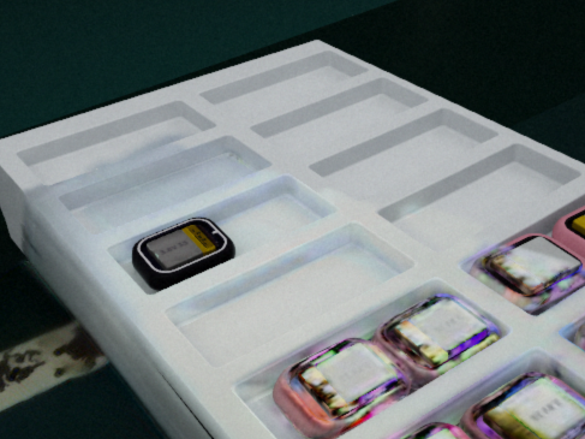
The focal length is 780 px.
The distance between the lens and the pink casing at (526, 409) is 12.3 inches.
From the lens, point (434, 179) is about 17.4 inches away.
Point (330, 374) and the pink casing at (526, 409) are 3.1 inches apart.
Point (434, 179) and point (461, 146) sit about 2.4 inches from each other.
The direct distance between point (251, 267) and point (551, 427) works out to 6.1 inches.
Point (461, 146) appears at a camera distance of 19.4 inches.
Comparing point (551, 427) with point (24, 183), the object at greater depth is point (24, 183).
